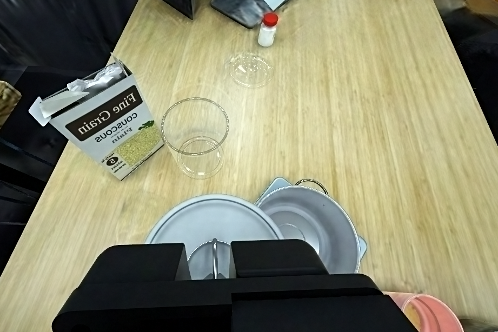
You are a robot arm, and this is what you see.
In the wrist-mounted camera's picture, how far above or below the tool's aim does the clear glass dish at (245, 74) appear (centimetres)? Answer: 14.1 up
Along the approach axis, how far is the clear drinking glass at (184, 133) ahead of the jaws (centimetres)? Answer: 23.4
I'm trying to aim at the clear drinking glass at (184, 133) — tell me the sideways and up/down shift. Report lengths in centimetres. Answer: 4.9 to the left, 4.7 up
Measure the sideways offset of the clear glass dish at (245, 74) from the jaws. Report lengths in centimetres. Answer: 6.4 to the right
